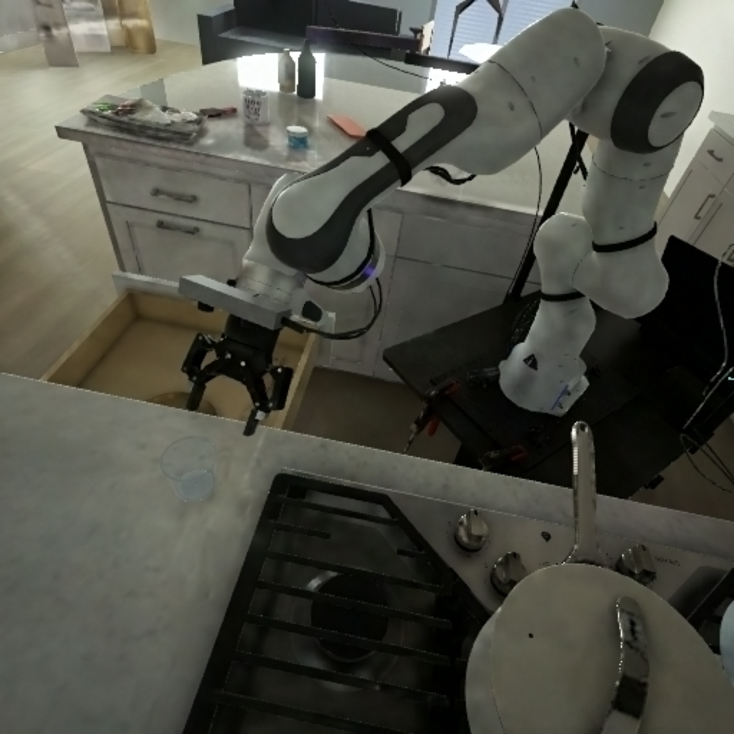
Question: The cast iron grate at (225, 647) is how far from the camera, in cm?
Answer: 47 cm.

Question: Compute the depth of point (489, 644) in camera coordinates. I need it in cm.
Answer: 40 cm.

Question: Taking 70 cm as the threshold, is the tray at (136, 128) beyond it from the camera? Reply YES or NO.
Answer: YES.

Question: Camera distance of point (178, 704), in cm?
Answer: 47 cm.

